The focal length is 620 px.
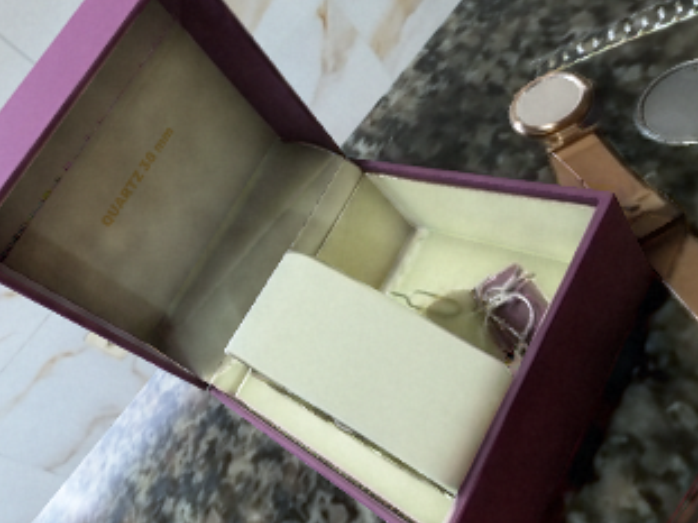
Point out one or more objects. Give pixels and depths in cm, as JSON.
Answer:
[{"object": "purple tag", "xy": [508, 299], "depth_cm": 22.9}]

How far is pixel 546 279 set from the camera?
233 millimetres

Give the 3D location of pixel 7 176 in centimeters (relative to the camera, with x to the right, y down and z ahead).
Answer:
(-9.2, -2.3, 15.6)

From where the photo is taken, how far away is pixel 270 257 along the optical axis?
240 millimetres

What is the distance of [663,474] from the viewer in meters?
0.187

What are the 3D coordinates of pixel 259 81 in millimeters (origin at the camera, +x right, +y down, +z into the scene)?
(-34, -67, 225)

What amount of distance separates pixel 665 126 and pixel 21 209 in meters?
0.230

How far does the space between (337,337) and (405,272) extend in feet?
0.346

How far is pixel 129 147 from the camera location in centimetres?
21.4

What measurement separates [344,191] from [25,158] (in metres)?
0.124

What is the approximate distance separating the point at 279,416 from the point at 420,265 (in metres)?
0.092

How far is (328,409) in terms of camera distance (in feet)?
0.536

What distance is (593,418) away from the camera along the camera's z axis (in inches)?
8.03

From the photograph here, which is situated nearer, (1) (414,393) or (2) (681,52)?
(1) (414,393)

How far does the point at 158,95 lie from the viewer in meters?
0.217

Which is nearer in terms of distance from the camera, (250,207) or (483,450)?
(483,450)

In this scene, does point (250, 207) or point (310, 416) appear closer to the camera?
point (310, 416)

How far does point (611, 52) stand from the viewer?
0.272 meters
